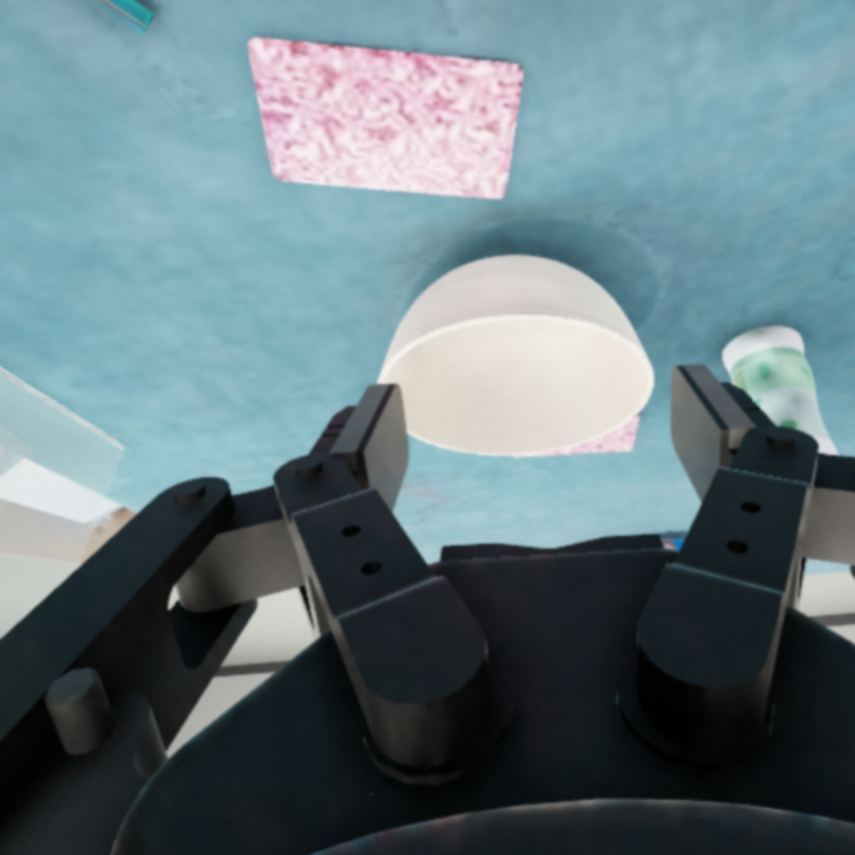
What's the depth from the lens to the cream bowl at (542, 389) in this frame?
Around 13 inches.
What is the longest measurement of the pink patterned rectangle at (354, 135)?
Around 3 inches.
